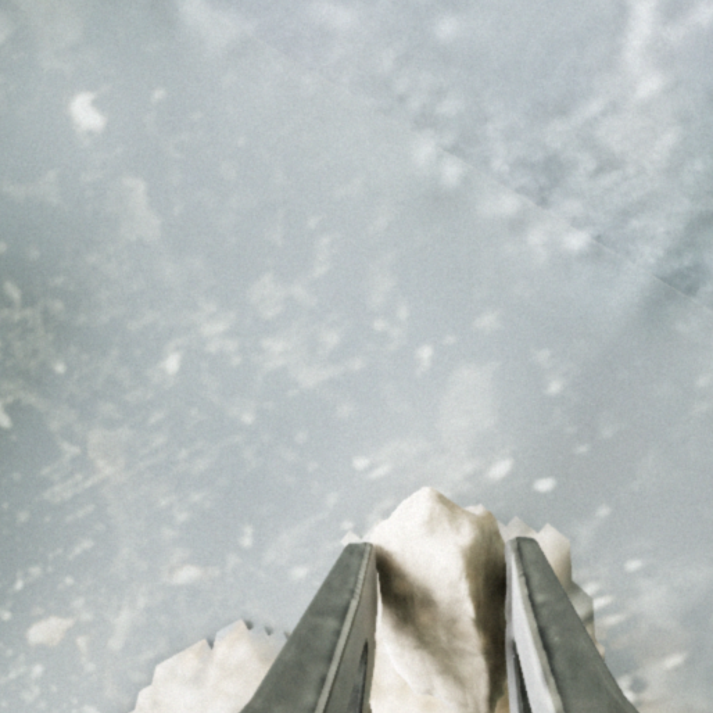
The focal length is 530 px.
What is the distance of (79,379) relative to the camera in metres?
0.163

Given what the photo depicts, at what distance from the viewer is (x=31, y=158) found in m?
0.158

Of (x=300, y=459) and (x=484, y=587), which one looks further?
(x=300, y=459)

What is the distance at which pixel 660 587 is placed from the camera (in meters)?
0.136

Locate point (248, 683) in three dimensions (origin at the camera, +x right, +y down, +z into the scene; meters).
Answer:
(-0.026, 0.087, 0.154)

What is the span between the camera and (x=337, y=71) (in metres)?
0.139

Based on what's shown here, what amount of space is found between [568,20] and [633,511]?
13.0 cm

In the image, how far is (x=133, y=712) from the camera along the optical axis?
6.59 inches

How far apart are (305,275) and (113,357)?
0.058m

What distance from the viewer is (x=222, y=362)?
15.4 cm

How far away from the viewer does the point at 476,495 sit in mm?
142

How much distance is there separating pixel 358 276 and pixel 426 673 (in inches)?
3.60

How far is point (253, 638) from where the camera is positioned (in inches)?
6.18

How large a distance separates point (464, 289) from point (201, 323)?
0.235 feet

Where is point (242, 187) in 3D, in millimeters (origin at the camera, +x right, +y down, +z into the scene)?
(-28, -45, 147)

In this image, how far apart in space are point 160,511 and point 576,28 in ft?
0.559

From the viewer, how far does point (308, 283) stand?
14.6 centimetres

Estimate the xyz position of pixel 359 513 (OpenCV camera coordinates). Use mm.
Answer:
(3, 43, 149)

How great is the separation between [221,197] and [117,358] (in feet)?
0.173
